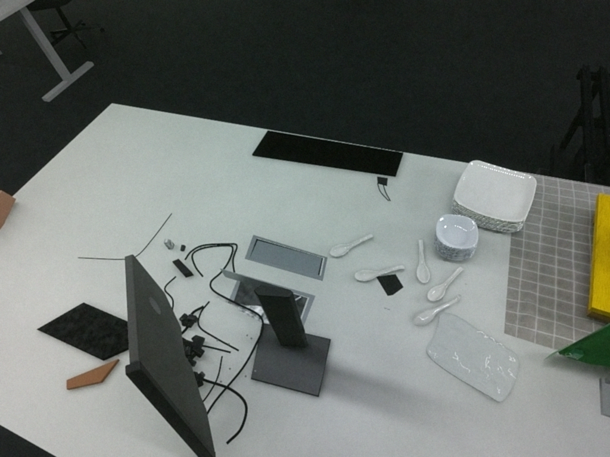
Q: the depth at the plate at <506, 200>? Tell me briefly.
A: About 1.3 m from the camera.
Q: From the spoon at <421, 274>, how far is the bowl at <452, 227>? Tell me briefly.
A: Estimated: 0.2 m.
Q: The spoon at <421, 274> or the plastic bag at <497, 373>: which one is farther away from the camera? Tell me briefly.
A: My answer is the spoon.
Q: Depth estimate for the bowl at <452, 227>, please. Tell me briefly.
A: Roughly 1.2 m from the viewpoint.
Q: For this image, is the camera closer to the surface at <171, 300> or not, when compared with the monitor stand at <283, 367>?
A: No
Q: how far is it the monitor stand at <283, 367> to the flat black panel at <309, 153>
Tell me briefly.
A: I'd say 0.9 m.
